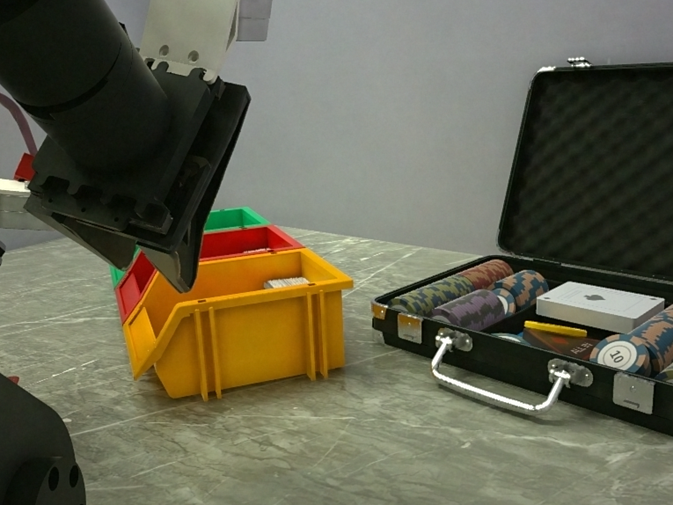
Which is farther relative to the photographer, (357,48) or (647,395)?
(357,48)

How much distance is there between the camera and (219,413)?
0.523 meters

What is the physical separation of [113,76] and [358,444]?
0.294 metres

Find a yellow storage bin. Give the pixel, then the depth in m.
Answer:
[307, 331], 0.564 m

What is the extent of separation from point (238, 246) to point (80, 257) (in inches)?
14.00

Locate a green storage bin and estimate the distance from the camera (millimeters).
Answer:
(229, 217), 879 millimeters

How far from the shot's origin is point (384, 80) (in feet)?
3.120

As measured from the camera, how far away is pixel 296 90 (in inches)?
41.61

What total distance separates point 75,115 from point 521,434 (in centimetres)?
35.1

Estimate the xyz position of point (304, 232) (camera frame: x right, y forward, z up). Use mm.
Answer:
(-50, 1090, 31)

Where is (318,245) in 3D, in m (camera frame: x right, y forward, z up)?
(-0.026, 1.010, 0.011)

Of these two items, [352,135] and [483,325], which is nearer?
[483,325]

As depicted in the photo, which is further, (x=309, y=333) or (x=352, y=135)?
(x=352, y=135)

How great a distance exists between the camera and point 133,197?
0.329 meters

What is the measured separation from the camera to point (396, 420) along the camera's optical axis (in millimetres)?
504

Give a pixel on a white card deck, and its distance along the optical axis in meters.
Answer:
(569, 303), 0.636 meters

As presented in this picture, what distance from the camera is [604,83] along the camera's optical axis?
74.3 cm

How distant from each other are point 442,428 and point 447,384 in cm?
5.7

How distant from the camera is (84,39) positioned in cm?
27.0

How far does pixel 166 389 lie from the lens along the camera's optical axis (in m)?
0.540

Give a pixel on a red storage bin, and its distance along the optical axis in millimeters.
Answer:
(259, 240), 773 millimeters
